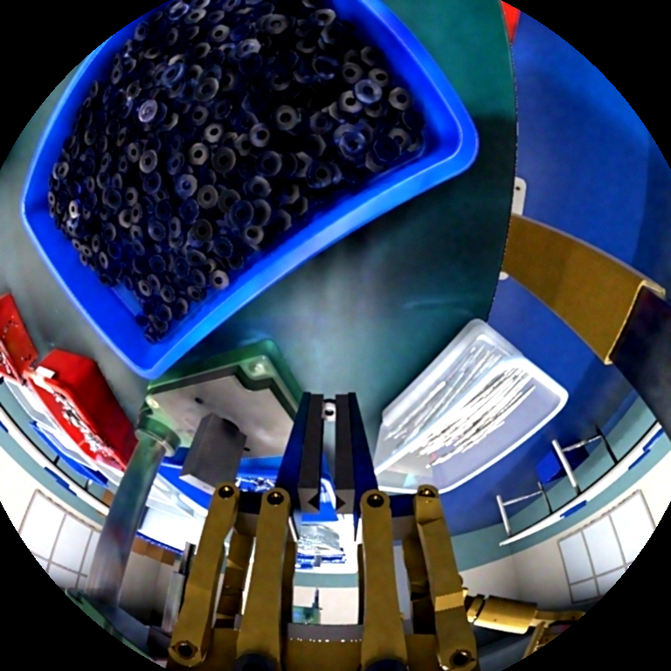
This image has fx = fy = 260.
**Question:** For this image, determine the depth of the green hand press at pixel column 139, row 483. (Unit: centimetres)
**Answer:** around 18.0 cm

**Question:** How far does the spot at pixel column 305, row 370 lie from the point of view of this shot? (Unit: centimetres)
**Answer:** around 22.8 cm

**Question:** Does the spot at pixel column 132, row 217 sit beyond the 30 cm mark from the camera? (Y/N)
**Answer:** N

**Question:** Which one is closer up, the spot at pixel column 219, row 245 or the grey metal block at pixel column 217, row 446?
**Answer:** the spot at pixel column 219, row 245

